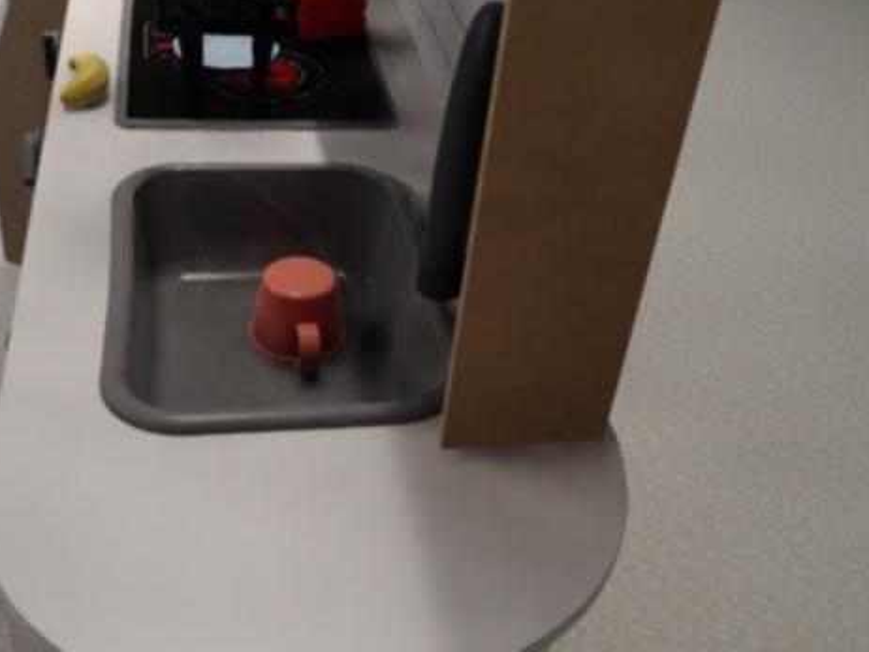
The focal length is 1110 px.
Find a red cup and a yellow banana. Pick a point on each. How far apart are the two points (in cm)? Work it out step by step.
Red cup: at (313, 322), depth ≈ 64.4 cm
Yellow banana: at (87, 81), depth ≈ 74.8 cm
Offset across the image ≈ 22.7 cm
Depth offset = 74.8 − 64.4 = 10.4 cm
Total distance = √(offset across the image² + depth offset²) = √(22.7² + 10.4²) = 25.0 cm
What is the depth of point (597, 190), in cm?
44.7
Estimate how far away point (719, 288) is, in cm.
167.3
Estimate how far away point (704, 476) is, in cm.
133.2
